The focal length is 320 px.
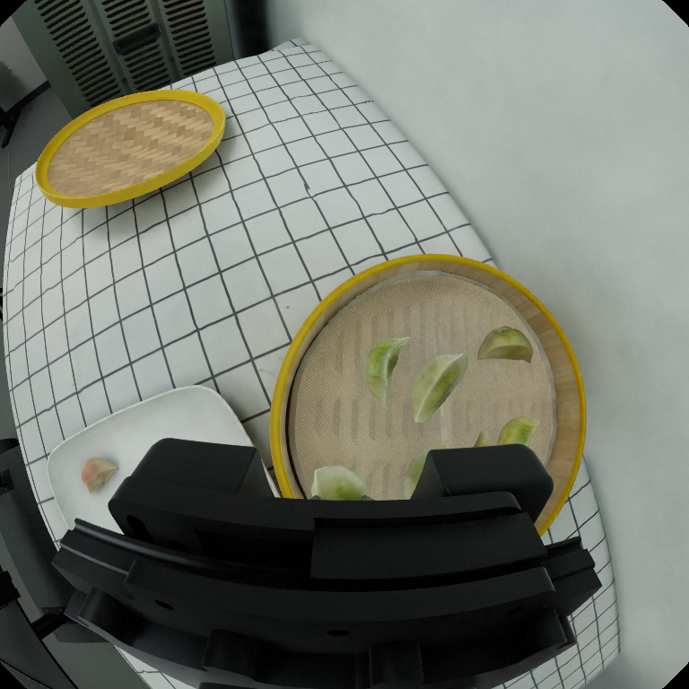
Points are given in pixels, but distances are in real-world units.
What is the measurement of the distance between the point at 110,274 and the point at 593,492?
602 millimetres

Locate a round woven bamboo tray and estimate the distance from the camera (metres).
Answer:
[100, 167], 0.278 metres

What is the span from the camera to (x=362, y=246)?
1.024 feet

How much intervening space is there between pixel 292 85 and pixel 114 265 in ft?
1.165

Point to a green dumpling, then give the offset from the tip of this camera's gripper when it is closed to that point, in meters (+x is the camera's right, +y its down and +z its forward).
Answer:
(441, 380), offset (0.076, -0.050, 0.092)

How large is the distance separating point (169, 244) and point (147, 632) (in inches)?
13.63

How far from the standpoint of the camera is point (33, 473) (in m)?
0.225

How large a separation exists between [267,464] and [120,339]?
0.192 meters

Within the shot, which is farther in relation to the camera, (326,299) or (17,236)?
(17,236)

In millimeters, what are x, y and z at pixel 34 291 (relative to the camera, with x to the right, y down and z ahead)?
(-393, -68, 271)

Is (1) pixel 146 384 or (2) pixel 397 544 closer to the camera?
(2) pixel 397 544

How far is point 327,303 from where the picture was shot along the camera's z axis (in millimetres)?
217

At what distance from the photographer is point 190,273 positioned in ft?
0.957

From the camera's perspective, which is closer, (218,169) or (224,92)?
(218,169)

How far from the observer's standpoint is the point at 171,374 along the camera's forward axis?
0.269 meters

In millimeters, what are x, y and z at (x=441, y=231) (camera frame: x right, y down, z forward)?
(105, -123, 324)

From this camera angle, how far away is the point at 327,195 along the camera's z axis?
12.70 inches

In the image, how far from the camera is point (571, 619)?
0.231 meters

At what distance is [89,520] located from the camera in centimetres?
22.0

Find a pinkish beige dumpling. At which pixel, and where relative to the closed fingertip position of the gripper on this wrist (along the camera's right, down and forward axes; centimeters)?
(92,477), offset (-23.0, 4.4, 6.9)
